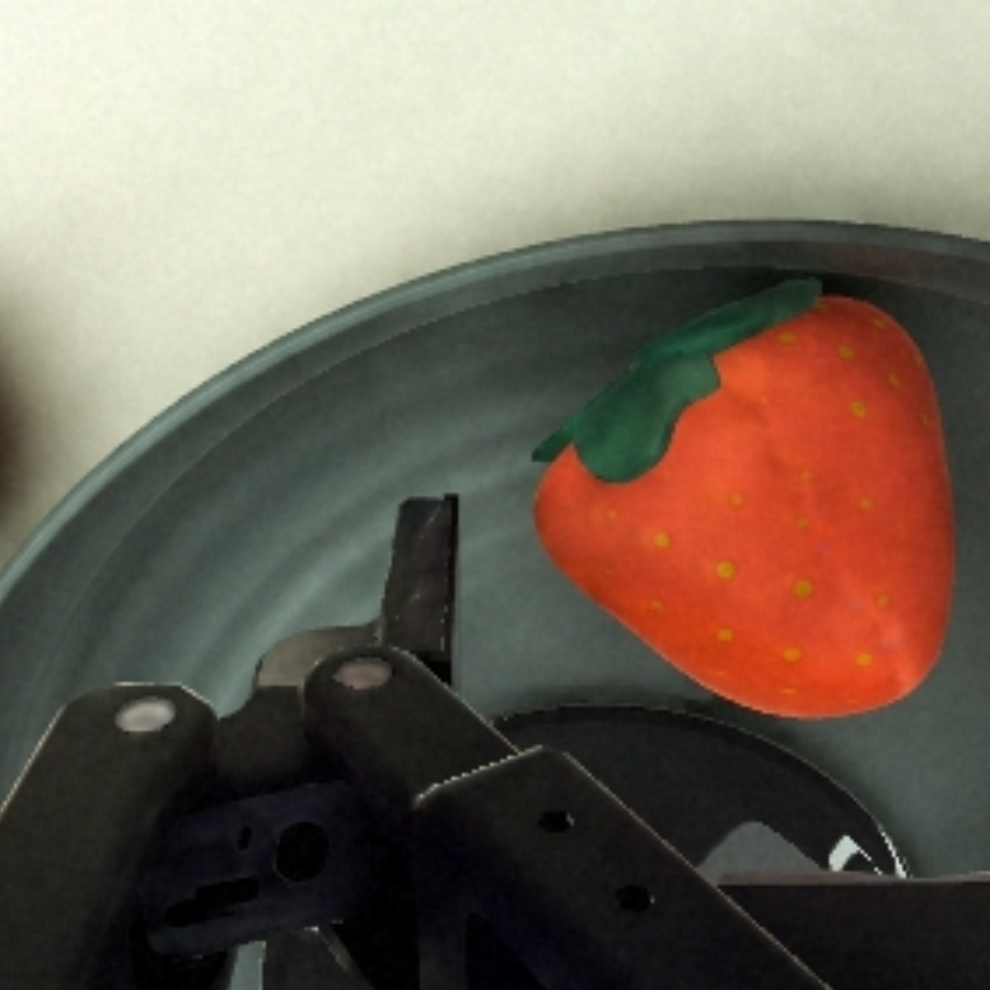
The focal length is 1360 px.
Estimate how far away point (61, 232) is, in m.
0.202
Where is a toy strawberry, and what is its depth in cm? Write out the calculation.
Pixel: (729, 540)
Edges: (636, 353), (937, 653)
Size in the image = sqrt((937 - 636)^2 + (653 - 353)^2) = 425 px
True size ≈ 4.9 cm
Distance from the camera = focal length * true size / size in the image = 1360 * 4.9 / 425 = 15.7 cm
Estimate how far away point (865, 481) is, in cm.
15.3
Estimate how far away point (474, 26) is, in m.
0.190
